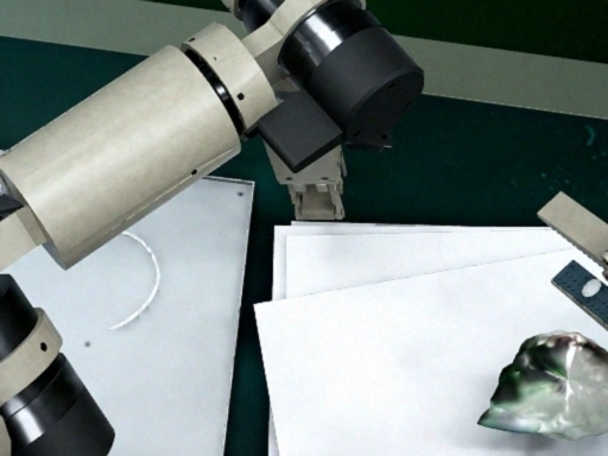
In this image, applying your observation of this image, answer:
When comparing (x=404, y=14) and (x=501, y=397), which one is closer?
(x=501, y=397)

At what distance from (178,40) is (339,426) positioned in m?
0.331

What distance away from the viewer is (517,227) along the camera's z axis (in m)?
1.266

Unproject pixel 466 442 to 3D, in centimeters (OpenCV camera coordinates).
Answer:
(10.9, 14.5, 120.5)

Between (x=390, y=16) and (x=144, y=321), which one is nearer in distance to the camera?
(x=144, y=321)

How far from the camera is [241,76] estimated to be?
0.933 m

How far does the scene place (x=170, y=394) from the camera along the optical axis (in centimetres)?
124.4

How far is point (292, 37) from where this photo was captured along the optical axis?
3.123 feet

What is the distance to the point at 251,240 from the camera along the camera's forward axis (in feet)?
4.240

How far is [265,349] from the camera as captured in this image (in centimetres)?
123.3

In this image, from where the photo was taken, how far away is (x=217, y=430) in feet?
4.064

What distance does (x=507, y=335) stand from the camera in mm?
1230

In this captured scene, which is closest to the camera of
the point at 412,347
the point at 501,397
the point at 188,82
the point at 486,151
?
the point at 188,82

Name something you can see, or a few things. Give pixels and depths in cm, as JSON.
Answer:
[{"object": "white panel", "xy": [362, 253], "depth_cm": 125.9}]

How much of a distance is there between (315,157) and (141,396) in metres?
0.356

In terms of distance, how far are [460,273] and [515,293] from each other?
0.041 metres

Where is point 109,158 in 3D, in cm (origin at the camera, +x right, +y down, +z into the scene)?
(-9.9, -3.5, 91.1)

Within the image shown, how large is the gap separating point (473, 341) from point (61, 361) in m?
0.379
